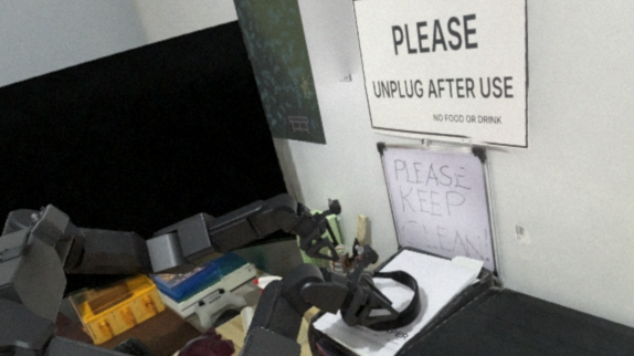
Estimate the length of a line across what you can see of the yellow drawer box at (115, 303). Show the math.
Real size ≈ 25.1 cm
Endpoints: (81, 321), (154, 285)
Size in the image = sqrt((154 - 81)^2 + (321 - 285)^2) = 81 px
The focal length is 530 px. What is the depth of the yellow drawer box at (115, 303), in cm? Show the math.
Depth = focal length * real size / size in the image = 530 * 25.1 / 81 = 164.2 cm
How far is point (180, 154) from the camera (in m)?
1.522
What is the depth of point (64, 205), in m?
1.560
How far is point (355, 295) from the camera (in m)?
0.953
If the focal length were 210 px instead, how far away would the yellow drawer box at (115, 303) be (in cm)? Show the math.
Depth = focal length * real size / size in the image = 210 * 25.1 / 81 = 65.1 cm
